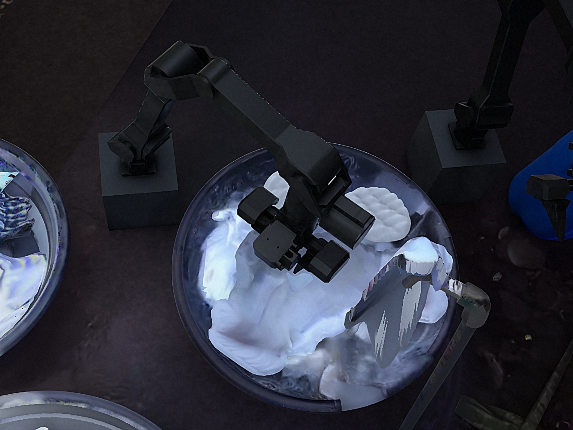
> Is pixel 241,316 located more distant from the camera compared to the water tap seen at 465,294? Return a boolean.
True
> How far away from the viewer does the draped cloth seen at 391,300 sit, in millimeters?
1030 millimetres
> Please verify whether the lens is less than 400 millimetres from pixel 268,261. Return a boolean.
False
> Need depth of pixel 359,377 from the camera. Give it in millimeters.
1196 millimetres
